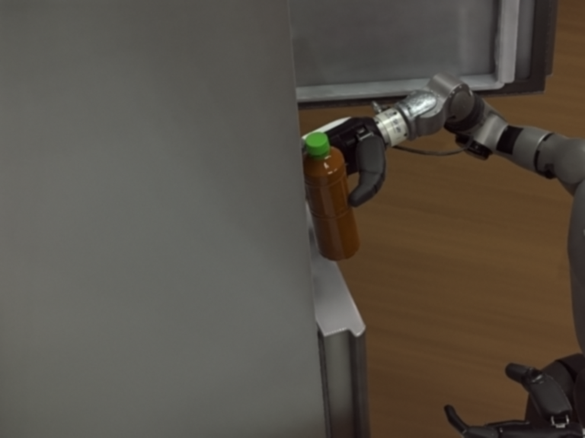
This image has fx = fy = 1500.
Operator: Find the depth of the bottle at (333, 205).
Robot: 2.04 meters.
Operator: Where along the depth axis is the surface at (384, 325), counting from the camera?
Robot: 3.44 meters.
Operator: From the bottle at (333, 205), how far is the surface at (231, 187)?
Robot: 0.24 meters.
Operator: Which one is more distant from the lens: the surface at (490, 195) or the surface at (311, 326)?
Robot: The surface at (490, 195).
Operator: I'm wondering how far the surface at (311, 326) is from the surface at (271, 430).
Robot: 0.21 meters.
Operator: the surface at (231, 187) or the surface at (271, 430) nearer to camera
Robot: The surface at (231, 187).
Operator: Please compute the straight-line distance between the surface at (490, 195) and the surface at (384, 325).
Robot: 0.50 meters.
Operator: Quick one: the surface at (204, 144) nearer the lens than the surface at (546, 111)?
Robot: Yep.
